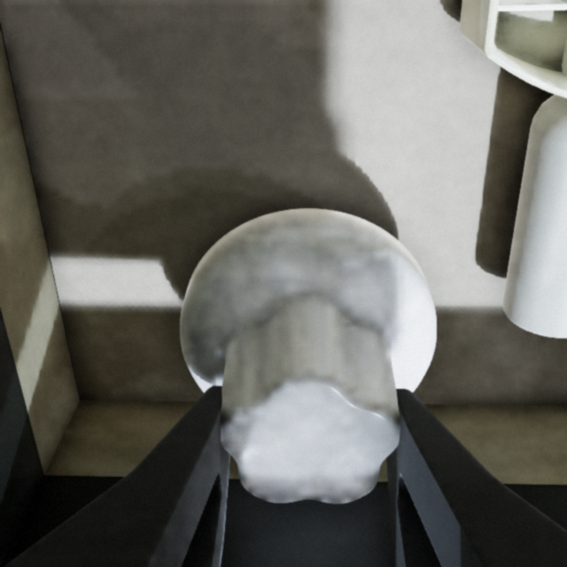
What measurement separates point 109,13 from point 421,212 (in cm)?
7.2

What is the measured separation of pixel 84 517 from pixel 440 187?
0.095m

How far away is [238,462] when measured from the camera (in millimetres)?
107

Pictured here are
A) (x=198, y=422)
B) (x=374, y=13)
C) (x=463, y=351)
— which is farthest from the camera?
(x=463, y=351)

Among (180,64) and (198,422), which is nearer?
(198,422)

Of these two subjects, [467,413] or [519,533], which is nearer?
[519,533]

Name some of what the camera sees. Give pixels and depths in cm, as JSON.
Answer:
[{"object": "white round-based knob", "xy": [347, 324], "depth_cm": 11.4}]

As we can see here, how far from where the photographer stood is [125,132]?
133mm

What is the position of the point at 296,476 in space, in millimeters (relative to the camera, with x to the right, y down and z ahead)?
(2, 31, 107)

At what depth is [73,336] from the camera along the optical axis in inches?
6.22

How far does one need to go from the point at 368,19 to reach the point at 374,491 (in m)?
0.093

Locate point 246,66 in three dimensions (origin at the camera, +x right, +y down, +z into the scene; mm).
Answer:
(-7, -41, 126)

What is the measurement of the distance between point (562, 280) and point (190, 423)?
7.3 cm

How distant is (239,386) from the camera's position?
0.104 m

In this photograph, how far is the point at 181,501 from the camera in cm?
7.6

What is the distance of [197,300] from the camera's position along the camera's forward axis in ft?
0.399

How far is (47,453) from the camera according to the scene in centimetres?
14.7

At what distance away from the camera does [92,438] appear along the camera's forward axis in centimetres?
15.5
